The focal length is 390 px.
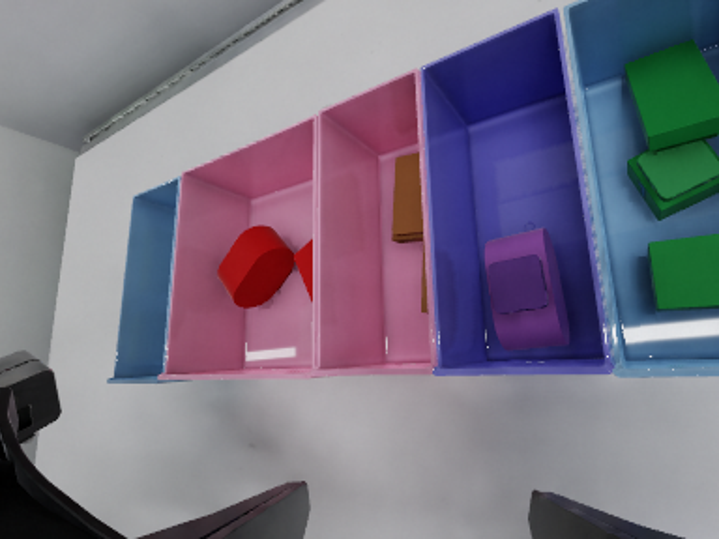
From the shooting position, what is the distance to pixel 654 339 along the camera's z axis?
18.1 centimetres

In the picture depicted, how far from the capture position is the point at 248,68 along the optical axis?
1.466 feet

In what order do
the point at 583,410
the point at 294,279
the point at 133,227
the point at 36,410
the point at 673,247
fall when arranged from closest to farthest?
the point at 673,247 → the point at 583,410 → the point at 36,410 → the point at 294,279 → the point at 133,227

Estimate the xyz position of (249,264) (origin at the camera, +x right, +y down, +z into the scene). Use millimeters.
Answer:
(-82, -4, 314)

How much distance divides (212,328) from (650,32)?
0.357 m

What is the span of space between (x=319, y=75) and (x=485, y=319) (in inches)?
11.07

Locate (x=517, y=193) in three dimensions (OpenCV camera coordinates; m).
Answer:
(0.101, -0.048, 0.236)

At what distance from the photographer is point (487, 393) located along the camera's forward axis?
0.233 m

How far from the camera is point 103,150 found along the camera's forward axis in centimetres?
63.2

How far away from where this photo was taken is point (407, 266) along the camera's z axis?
279mm

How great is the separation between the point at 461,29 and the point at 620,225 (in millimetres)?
194

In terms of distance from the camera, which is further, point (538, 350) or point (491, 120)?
point (491, 120)

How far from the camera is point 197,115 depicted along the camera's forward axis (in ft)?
1.616

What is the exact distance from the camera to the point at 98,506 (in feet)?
1.553

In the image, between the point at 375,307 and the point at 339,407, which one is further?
the point at 339,407

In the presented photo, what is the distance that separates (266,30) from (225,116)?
0.112 metres

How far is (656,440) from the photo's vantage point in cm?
17.9
